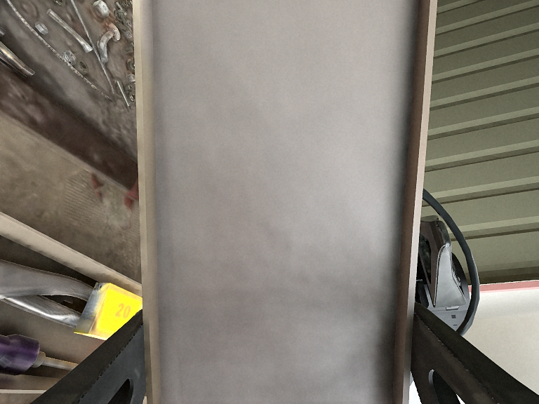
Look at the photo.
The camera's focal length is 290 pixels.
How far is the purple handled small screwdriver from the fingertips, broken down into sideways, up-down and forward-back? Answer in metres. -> left 0.150 m, down 0.072 m and forward 0.033 m
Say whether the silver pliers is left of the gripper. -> yes
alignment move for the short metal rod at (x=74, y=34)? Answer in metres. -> left 0.187 m and up 0.082 m
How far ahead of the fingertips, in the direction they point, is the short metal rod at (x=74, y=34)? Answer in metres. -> 0.244 m
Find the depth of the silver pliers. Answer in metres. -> 0.170 m
